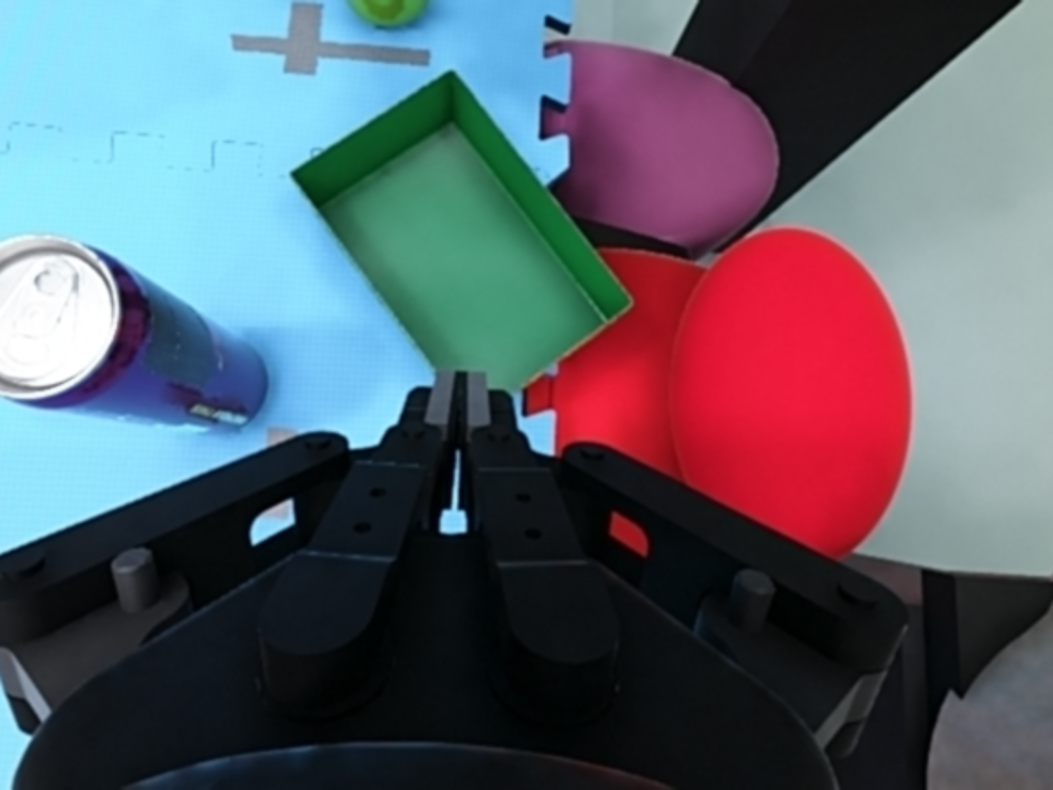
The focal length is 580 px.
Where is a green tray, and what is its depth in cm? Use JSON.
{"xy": [441, 282], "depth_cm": 33.7}
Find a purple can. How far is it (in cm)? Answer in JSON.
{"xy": [117, 368], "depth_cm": 18.9}
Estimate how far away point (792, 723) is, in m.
0.061
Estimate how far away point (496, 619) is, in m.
0.073
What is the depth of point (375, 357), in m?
0.331
